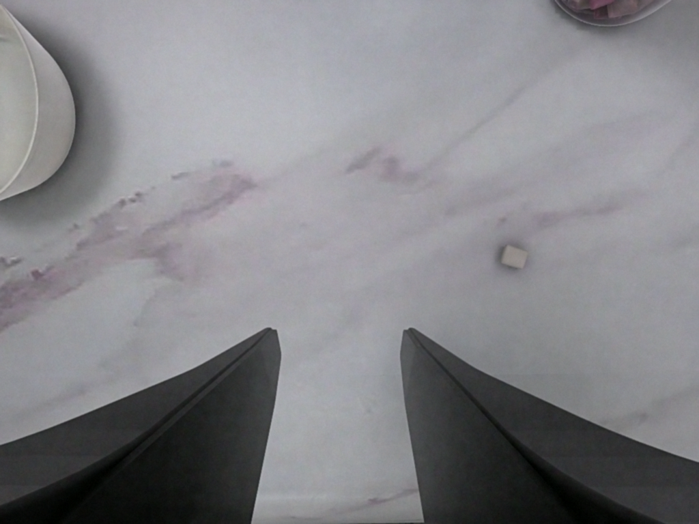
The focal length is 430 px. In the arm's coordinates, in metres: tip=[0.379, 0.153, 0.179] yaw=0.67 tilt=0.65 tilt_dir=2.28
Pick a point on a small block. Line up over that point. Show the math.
Small block: at (517, 255)
Spot straight below the gripper: (352, 264)
Offset right in the picture ≈ 0.097 m
Offset up in the picture ≈ 0.007 m
Picture right, in the arm's axes = (cos(yaw), sin(yaw)) = (cos(0.67), sin(0.67)) = (0.784, 0.621)
Picture up, in the arm's axes = (-sin(yaw), cos(yaw)) = (-0.621, 0.784)
Move = offset right * picture right + offset up * picture up = 0.097 * (0.784, 0.621) + 0.007 * (-0.621, 0.784) = (0.072, 0.066) m
Goal = tip + move = (0.379, 0.153) + (0.072, 0.066) = (0.451, 0.219) m
Length of the move = sqrt(0.072^2 + 0.066^2) = 0.098 m
Already lined up (within 0.02 m)? 0.098 >= 0.02, so no
